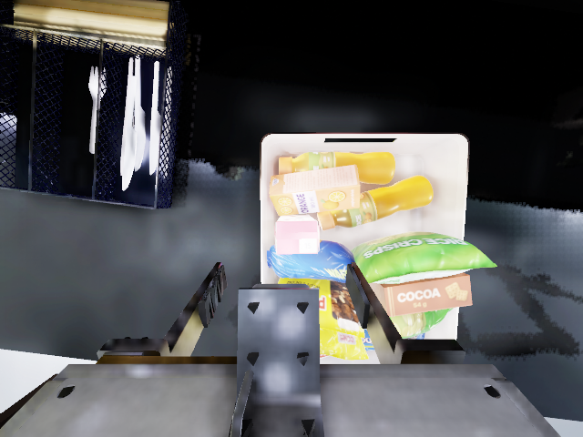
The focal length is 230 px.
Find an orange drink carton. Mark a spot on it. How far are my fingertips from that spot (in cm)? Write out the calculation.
Where the fingertips would meet: at (286, 274), depth: about 18.5 cm
Orange drink carton: at (305, 195), depth: about 30.4 cm
Forward = object depth - fingertip depth = 30.4 - 18.5 = 11.9 cm
Right of the fingertips: about 2.3 cm
Down from the fingertips: about -7.5 cm
Straight-line distance = sqrt(forward^2 + right^2 + down^2) = sqrt(11.9^2 + 2.3^2 + (-7.5)^2) = 14.3 cm
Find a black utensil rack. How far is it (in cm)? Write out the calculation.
Location: (66, 147)
Edge pixels: (4, 104), (179, 104)
Size in the image = 179 - 4 = 175 px
Actual size: about 26.7 cm
Depth = focal length * actual size / size in the image = 230 * 26.7 / 175 = 35.1 cm
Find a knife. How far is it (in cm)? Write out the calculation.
Location: (139, 112)
Edge pixels: (140, 58), (140, 167)
Size in the image = 167 - 58 = 109 px
Actual size: about 16.5 cm
Depth = focal length * actual size / size in the image = 230 * 16.5 / 109 = 34.8 cm
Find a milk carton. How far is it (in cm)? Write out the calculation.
Location: (303, 239)
Edge pixels: (274, 234), (319, 234)
Size in the image = 319 - 274 = 45 px
Actual size: about 4.9 cm
Depth = focal length * actual size / size in the image = 230 * 4.9 / 45 = 25.0 cm
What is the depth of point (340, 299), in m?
0.287
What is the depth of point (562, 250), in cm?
38.6
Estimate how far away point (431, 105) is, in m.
0.368
